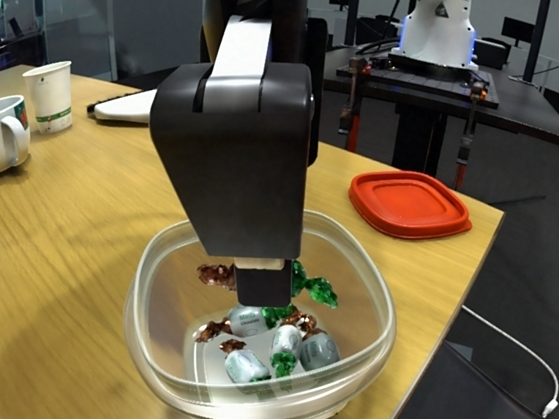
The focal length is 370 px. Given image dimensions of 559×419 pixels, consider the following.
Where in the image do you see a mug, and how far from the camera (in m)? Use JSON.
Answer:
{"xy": [4, 137], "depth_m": 0.398}

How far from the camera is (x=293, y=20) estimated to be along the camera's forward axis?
0.071 m

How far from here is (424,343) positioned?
0.216 meters

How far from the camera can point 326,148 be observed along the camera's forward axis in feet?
1.594

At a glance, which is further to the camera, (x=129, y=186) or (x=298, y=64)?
(x=129, y=186)

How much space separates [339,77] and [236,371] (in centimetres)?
59.2

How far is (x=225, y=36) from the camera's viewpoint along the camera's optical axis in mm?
68

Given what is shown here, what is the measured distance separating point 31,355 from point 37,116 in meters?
0.492

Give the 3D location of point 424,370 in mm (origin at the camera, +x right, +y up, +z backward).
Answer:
(87, -98, -199)

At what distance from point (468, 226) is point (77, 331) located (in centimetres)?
34.8

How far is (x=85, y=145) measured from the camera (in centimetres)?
49.7

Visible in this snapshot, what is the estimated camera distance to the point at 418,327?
0.228m

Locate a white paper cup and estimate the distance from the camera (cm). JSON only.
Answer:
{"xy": [49, 82], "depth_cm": 50.9}

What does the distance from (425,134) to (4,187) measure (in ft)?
2.337

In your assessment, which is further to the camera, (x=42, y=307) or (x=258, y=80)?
(x=42, y=307)

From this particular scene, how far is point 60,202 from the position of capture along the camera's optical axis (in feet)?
1.188

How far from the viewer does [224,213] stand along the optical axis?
0.080 m

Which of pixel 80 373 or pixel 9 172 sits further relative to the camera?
pixel 9 172

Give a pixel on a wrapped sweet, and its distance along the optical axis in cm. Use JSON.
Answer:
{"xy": [241, 367], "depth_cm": 18.1}

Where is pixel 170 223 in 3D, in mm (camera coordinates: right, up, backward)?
(-99, -11, -330)
